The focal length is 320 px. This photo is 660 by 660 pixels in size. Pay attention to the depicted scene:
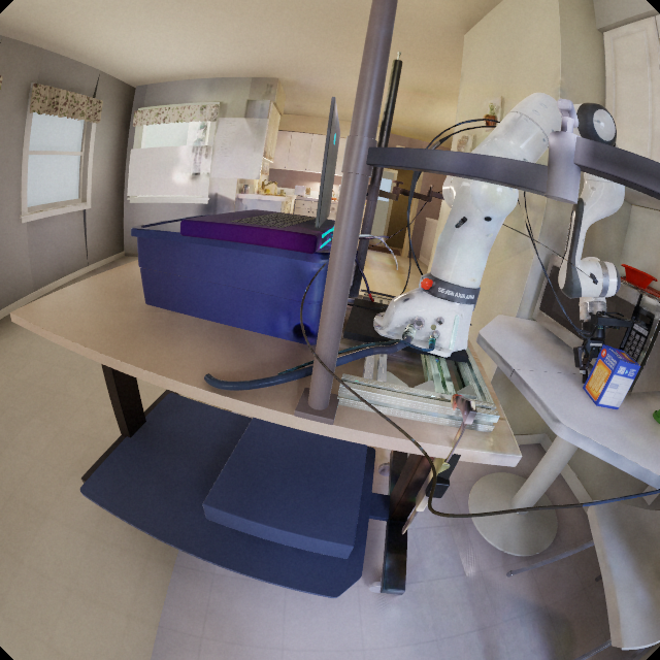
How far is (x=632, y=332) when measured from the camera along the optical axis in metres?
0.62

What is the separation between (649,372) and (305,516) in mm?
1131

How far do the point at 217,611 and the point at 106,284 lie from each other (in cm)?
105.2

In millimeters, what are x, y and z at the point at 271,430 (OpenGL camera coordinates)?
(-210, -363, -1086)

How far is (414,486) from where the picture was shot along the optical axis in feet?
2.69

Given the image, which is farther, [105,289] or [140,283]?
[140,283]

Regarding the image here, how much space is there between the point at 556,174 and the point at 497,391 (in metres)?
1.37

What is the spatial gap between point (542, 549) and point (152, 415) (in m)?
1.72

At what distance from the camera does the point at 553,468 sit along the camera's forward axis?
888 mm

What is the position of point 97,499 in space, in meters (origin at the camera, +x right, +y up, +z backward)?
(-0.749, -0.547, -0.716)

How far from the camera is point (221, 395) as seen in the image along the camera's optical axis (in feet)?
1.53

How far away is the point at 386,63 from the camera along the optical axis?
26.7cm

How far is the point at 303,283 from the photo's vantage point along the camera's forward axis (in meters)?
0.60

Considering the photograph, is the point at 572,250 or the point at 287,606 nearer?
the point at 572,250

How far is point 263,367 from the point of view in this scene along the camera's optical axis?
1.835 ft

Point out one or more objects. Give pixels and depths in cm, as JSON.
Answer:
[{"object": "thick cord", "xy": [229, 386], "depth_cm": 46.2}, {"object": "blue snack box", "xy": [613, 392], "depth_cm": 56.2}]

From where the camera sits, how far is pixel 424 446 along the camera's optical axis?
43.8cm

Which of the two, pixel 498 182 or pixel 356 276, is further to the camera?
pixel 356 276
